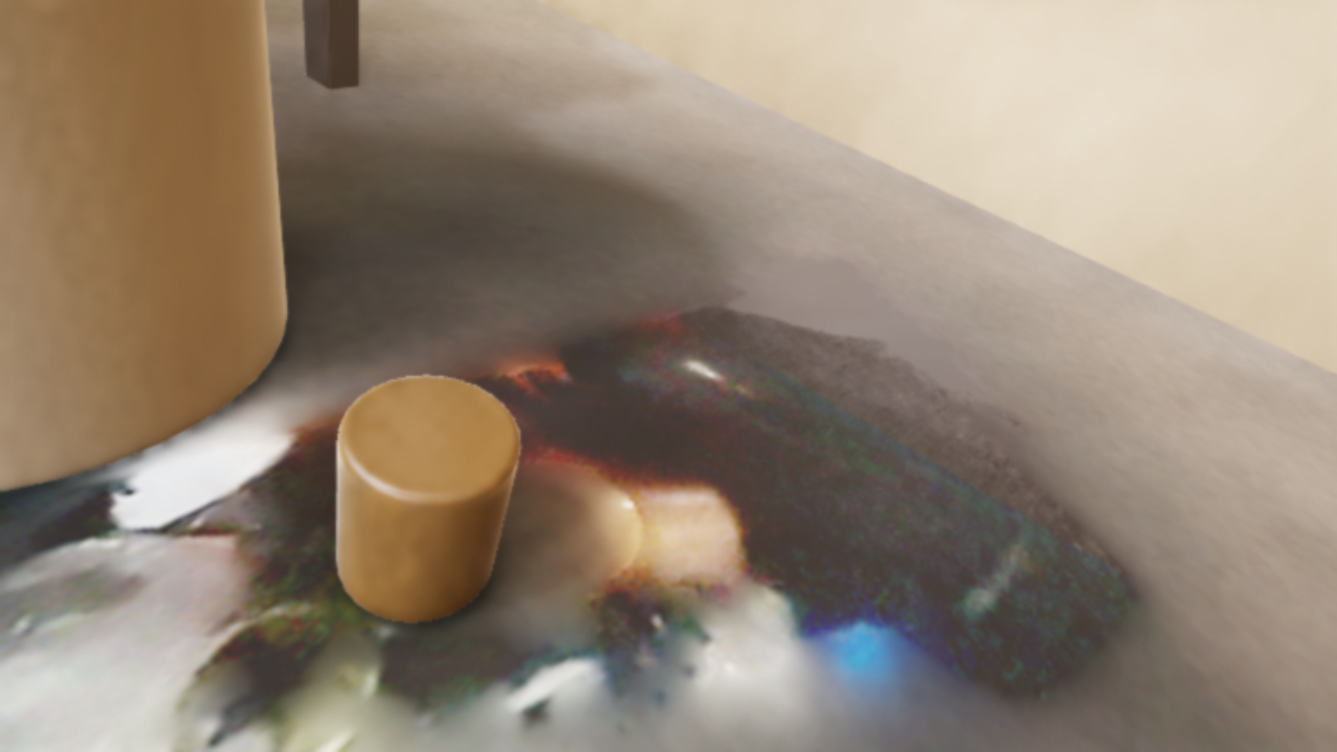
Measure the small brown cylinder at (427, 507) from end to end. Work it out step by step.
Actual span ≈ 12.9 cm
Opposite edges: (425, 621), (430, 376)
Span in the image = √((430 − 425)² + (621 − 376)²) = 245 px
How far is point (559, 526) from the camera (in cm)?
44.3
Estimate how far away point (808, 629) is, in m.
0.435
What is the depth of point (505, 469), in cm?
32.9
